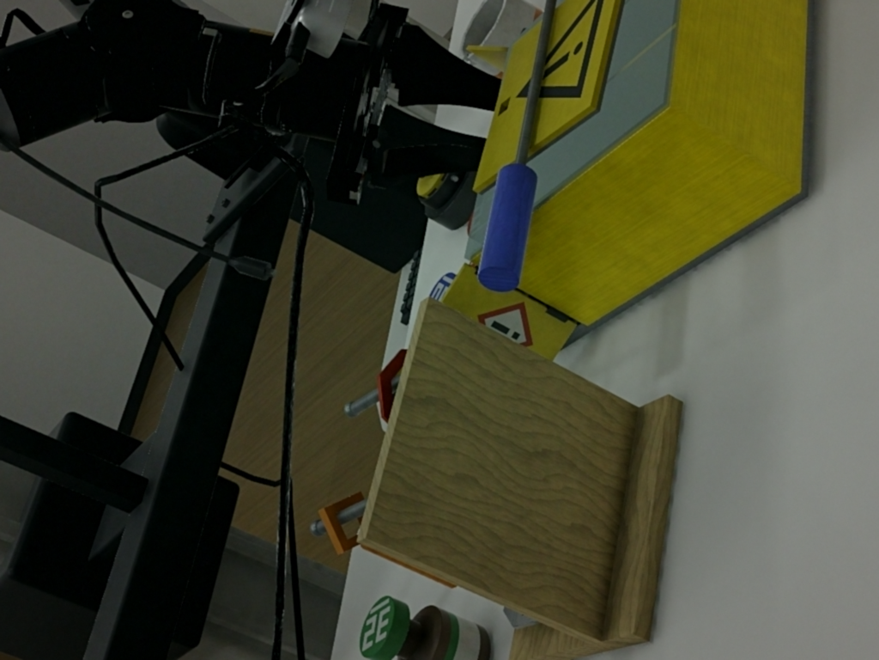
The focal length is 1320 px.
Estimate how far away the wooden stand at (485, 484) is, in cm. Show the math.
Actual size: about 13.7 cm
Opposite edges: (382, 442), (661, 556)
Size in the image = sqrt((661 - 382)^2 + (556 - 442)^2) = 301 px
Distance from the camera = focal length * actual size / size in the image = 1320 * 13.7 / 301 = 60.1 cm
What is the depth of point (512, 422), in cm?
60.3
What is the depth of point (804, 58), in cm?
66.7
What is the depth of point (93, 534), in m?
1.15
